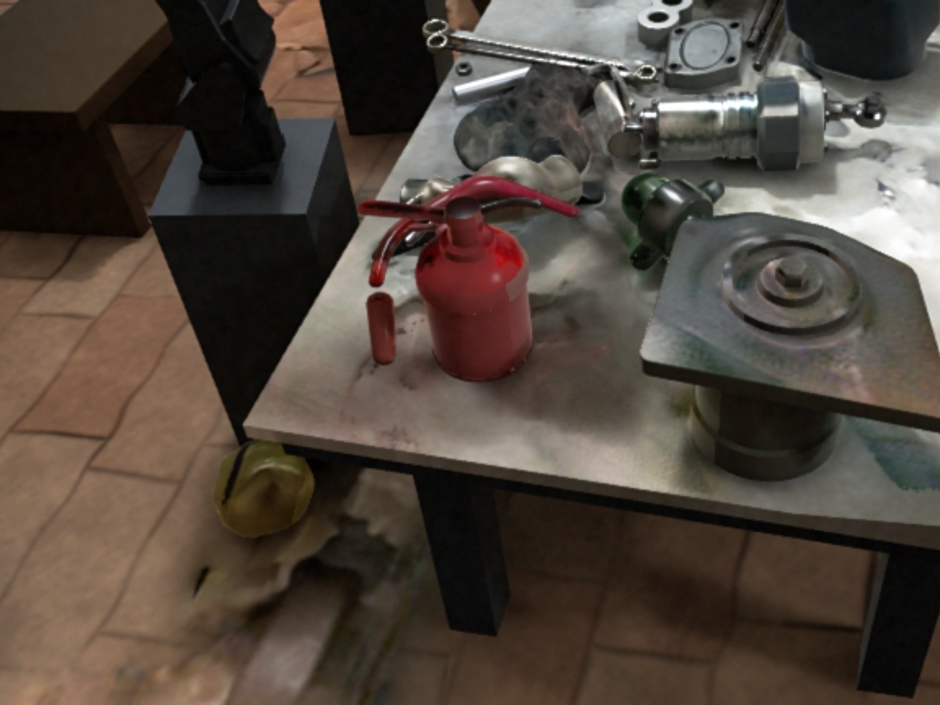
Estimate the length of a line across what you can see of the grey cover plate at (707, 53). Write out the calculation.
Physical size: about 7.0 cm
Edge pixels: (666, 53), (740, 53)
Size in the image = 740 - 666 = 74 px
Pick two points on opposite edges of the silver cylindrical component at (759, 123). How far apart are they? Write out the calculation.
Physical size: about 22.5 cm
Edge pixels: (621, 123), (884, 123)
Size in the image = 884 - 621 = 263 px
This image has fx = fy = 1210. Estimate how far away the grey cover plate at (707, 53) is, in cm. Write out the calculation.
Depth = focal length * physical size / size in the image = 1210 * 7.0 / 74 = 114.5 cm
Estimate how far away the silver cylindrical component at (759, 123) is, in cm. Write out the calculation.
Depth = focal length * physical size / size in the image = 1210 * 22.5 / 263 = 103.5 cm
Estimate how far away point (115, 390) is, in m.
1.391
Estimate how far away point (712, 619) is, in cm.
107.4
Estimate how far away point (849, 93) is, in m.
1.119
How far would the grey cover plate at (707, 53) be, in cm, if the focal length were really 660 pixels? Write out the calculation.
Depth = focal length * physical size / size in the image = 660 * 7.0 / 74 = 62.4 cm
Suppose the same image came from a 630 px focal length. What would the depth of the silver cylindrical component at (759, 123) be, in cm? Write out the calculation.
Depth = focal length * physical size / size in the image = 630 * 22.5 / 263 = 53.9 cm
